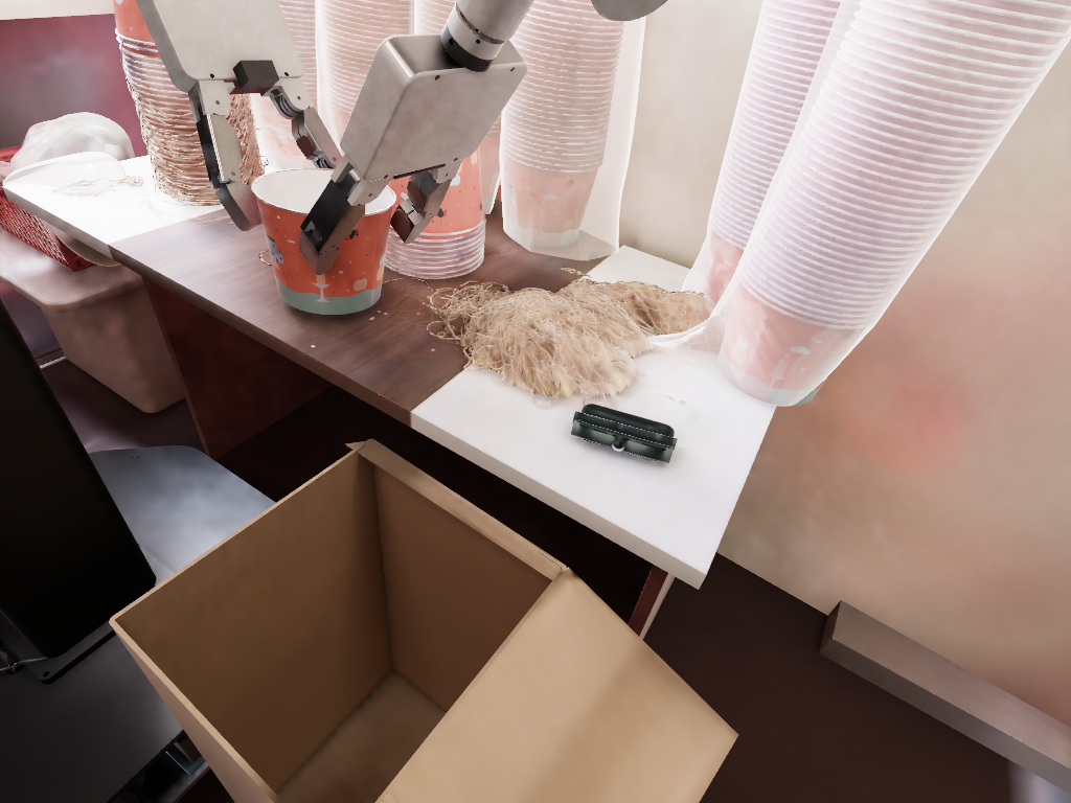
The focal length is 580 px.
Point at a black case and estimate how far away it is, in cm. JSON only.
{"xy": [618, 431], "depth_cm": 62.2}
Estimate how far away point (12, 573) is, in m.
0.632
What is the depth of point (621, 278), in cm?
93.1
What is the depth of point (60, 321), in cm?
140.3
